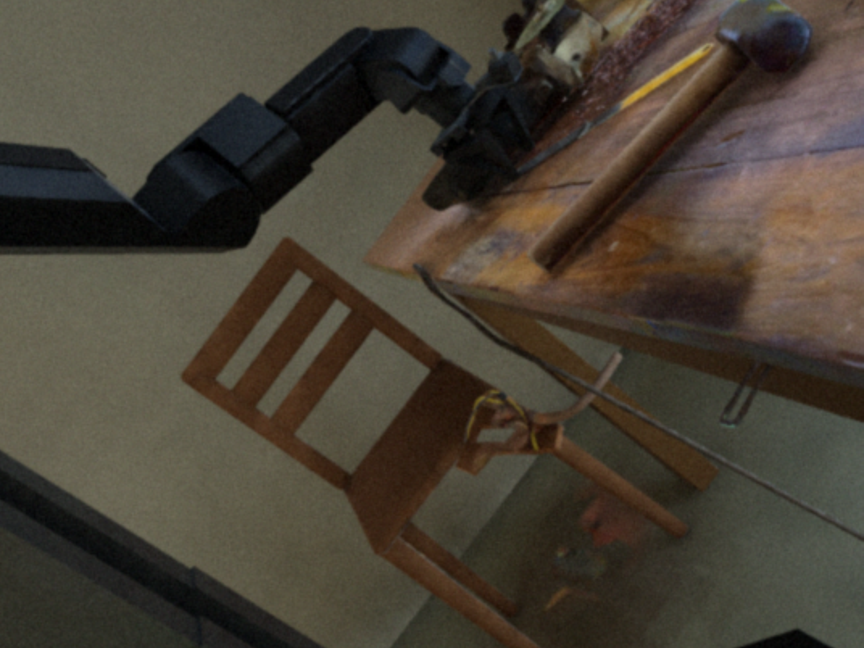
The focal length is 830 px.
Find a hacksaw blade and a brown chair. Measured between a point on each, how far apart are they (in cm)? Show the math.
Hacksaw blade: at (547, 152), depth ≈ 95.6 cm
Brown chair: at (427, 429), depth ≈ 157.0 cm
Gap in the image plane ≈ 37.5 cm
Depth gap = 157.0 - 95.6 = 61.4 cm
Total distance = √(gap in the image plane² + depth gap²) = √(37.5² + 61.4²) = 71.9 cm
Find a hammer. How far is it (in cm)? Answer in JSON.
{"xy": [756, 18], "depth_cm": 60.4}
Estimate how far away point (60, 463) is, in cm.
199.1
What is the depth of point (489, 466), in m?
2.18
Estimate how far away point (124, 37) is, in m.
1.85
